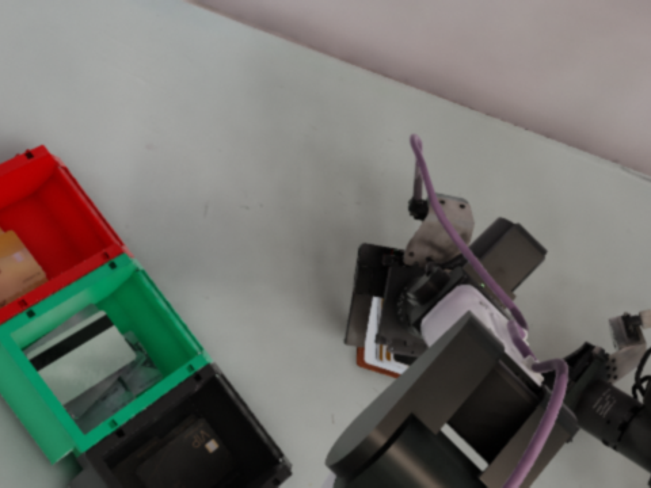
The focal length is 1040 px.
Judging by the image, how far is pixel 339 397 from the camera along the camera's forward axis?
1.057m

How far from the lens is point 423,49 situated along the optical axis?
51.47 inches

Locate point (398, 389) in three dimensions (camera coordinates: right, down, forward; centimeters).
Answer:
(4.3, 8.6, 61.5)

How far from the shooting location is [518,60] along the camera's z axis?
4.345 feet

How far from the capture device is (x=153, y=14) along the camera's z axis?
1163mm

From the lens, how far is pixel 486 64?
1331 millimetres

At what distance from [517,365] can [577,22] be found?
0.739 metres

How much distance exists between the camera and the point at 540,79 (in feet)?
4.449

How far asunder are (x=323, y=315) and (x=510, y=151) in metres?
0.421

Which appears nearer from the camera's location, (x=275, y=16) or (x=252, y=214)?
(x=252, y=214)

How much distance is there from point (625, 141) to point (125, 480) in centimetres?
90.0

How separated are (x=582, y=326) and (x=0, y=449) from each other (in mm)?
732

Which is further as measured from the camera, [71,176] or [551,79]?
[551,79]

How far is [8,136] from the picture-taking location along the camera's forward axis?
39.24 inches

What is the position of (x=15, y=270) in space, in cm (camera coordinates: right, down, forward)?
(-27.7, 2.4, 92.6)

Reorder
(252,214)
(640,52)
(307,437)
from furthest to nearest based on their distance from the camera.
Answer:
(640,52), (252,214), (307,437)

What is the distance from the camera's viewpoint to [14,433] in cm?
87.0
